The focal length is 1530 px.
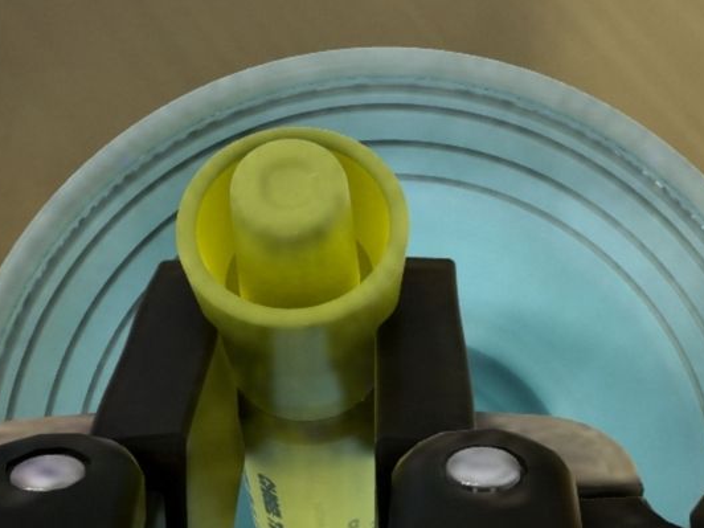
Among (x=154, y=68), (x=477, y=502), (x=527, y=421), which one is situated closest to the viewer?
(x=477, y=502)

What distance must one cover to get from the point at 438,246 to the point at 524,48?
3.24 inches

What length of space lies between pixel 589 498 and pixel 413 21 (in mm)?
198

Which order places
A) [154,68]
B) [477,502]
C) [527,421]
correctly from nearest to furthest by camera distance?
[477,502]
[527,421]
[154,68]

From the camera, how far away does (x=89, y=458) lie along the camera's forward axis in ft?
0.33

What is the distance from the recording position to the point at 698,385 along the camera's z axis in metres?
0.19

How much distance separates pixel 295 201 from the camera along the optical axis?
0.12 meters

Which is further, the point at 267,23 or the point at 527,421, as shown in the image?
the point at 267,23

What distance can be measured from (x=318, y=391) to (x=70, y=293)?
0.181ft

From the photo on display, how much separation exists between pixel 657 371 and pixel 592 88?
100 millimetres

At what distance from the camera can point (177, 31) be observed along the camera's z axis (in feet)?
0.97

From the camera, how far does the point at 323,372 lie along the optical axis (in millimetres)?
126

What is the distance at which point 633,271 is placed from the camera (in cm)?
19.1

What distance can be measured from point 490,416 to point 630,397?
0.11m

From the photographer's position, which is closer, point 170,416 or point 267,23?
point 170,416

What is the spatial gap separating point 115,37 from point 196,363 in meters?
0.19

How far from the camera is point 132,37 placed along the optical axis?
29.6 cm

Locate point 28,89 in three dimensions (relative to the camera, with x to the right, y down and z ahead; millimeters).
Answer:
(-62, -34, 295)

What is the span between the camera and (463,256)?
0.23 meters

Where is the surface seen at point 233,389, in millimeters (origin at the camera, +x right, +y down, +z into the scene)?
(-10, 11, 136)

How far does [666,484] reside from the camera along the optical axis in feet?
0.70

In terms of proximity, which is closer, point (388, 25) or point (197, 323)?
point (197, 323)

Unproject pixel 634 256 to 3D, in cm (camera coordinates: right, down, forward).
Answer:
(3.5, -0.1, 18.6)
